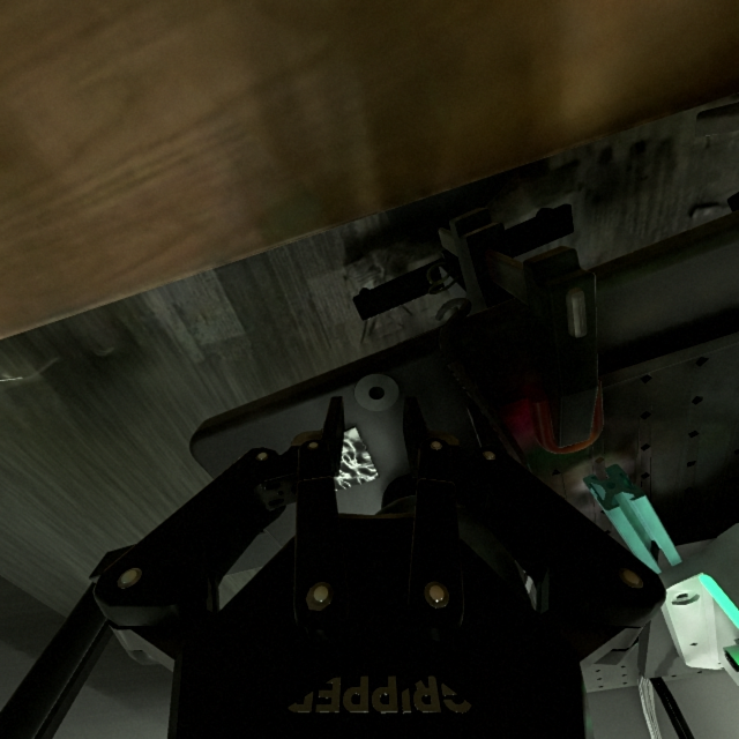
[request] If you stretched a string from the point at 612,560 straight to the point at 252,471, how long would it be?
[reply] 10.6 centimeters
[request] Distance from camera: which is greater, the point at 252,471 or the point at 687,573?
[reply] The point at 687,573
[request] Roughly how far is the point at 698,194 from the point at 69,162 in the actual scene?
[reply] 125.6 centimeters
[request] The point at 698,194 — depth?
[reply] 81.2 centimeters
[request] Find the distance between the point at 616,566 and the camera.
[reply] 7.6 centimeters
